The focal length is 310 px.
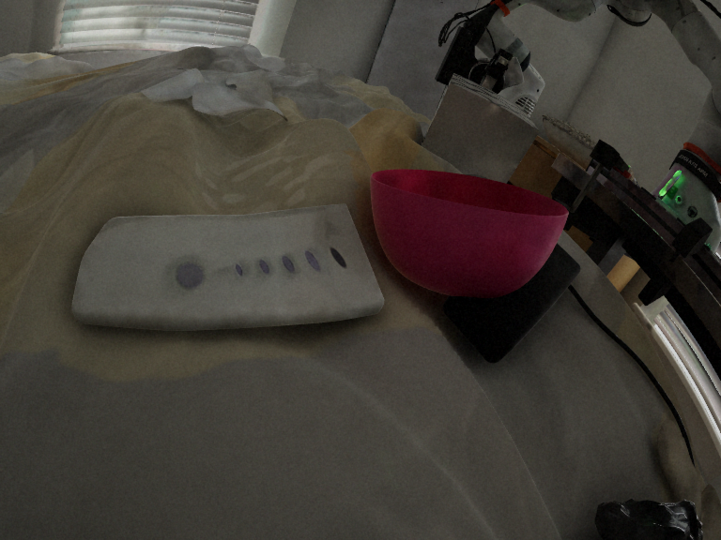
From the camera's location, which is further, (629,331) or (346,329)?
(629,331)

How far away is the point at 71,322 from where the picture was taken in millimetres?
71

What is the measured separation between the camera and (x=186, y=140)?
6.92 inches

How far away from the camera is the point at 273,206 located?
0.657 feet

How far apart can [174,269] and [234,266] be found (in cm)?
2.2

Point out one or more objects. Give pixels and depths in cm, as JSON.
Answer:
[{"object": "white remote control", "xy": [274, 253], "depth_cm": 11.8}, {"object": "pink bowl", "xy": [493, 247], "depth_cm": 12.8}, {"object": "black power brick", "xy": [509, 319], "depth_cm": 15.1}, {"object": "crumpled white napkin", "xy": [218, 98], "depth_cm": 26.7}]

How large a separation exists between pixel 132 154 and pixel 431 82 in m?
1.286

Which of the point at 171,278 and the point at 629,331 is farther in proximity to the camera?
the point at 629,331

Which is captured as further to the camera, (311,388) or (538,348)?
(538,348)

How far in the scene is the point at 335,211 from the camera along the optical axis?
158 millimetres

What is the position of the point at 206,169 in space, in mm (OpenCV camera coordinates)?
(-120, -79, 216)

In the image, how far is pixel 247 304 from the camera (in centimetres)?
9.6

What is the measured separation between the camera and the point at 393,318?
12.6cm

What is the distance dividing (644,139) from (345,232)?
1.773 meters

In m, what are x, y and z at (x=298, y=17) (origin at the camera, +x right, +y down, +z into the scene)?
(-0.226, -0.914, 0.865)

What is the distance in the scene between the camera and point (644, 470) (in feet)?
0.322

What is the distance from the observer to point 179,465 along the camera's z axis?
3.7 cm

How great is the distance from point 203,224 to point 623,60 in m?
2.100
